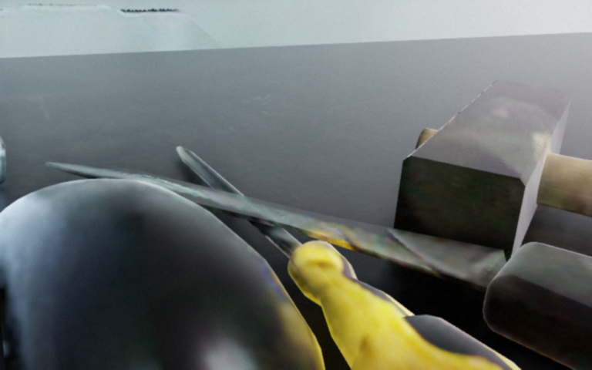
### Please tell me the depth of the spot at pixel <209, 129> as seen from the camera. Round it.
It's 34 cm away.

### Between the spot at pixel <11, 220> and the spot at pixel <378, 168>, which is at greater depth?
The spot at pixel <378, 168> lies farther out.

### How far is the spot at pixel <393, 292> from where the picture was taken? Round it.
Roughly 20 cm from the viewpoint.

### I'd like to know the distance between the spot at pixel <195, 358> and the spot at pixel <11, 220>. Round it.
approx 8 cm

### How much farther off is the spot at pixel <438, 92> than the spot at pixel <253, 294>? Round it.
Around 33 cm, I think.

